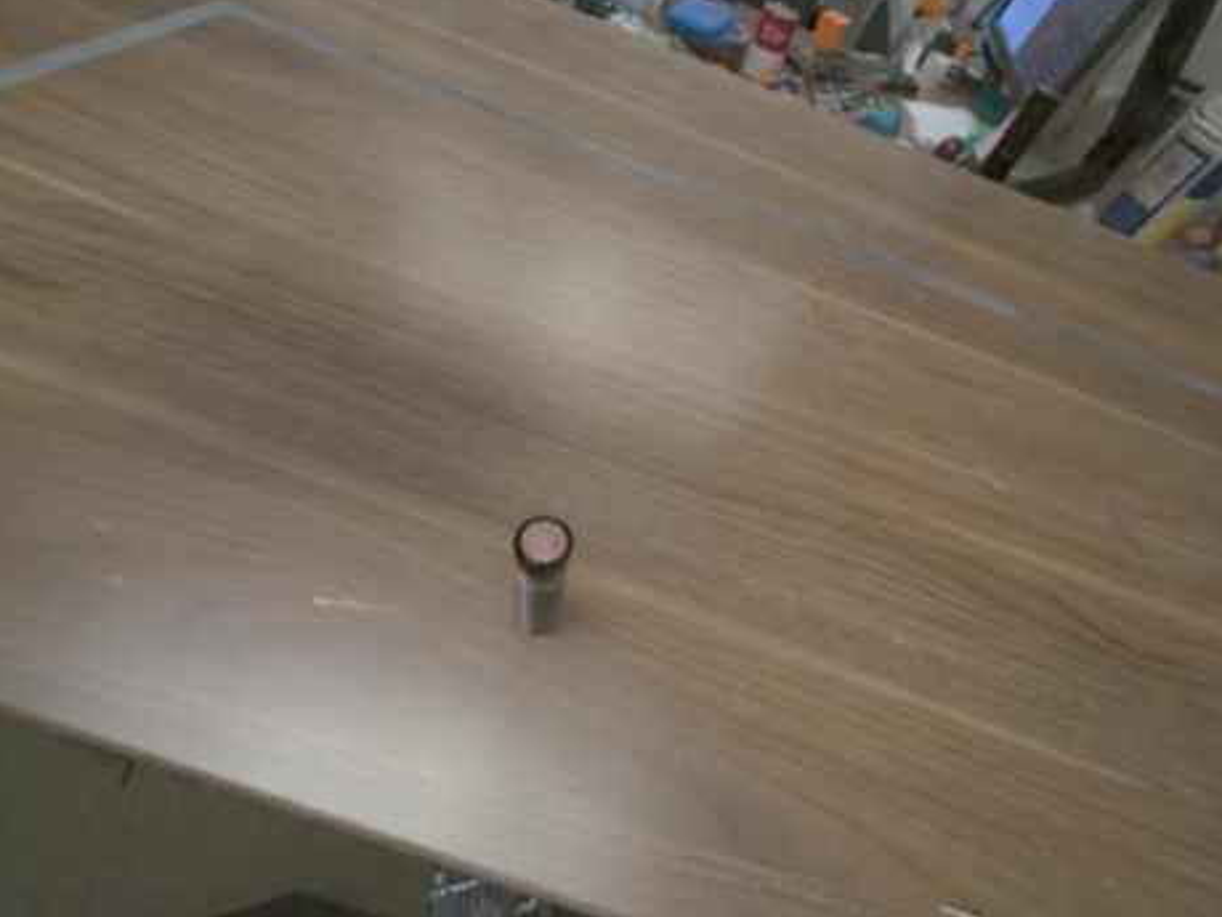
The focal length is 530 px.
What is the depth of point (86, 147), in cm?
31.3
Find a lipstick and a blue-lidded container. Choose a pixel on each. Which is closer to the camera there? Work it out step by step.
Lipstick: at (535, 548), depth ≈ 16.5 cm
Blue-lidded container: at (705, 17), depth ≈ 82.7 cm
Depths: 16.5 < 82.7
Answer: lipstick
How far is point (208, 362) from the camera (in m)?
0.256
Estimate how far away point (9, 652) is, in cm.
18.0
